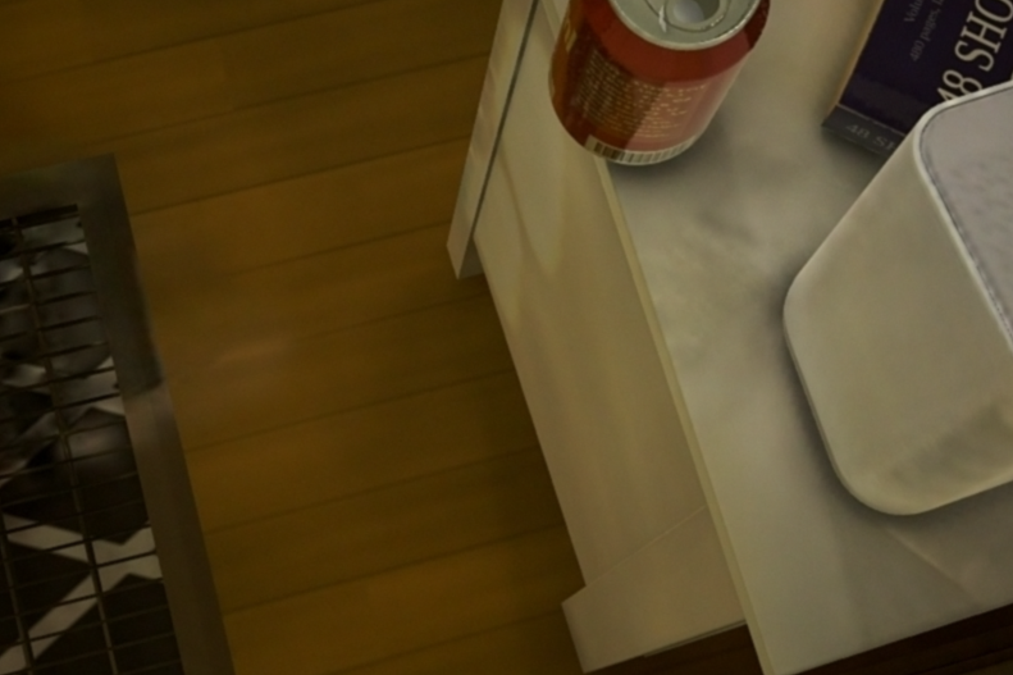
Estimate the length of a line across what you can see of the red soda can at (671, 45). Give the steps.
Actual span: about 6.4 cm
Edges: (566, 12), (742, 67)
Apparent span = sqrt((742 - 566)^2 + (67 - 12)^2) = 184 px
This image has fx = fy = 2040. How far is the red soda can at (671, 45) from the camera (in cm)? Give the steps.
Distance from the camera = focal length * actual span / apparent span = 2040 * 6.4 / 184 = 71.0 cm
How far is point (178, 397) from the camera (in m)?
1.404
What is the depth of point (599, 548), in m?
1.194
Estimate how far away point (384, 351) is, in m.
1.426
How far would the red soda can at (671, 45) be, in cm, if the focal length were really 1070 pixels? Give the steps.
Distance from the camera = focal length * actual span / apparent span = 1070 * 6.4 / 184 = 37.2 cm
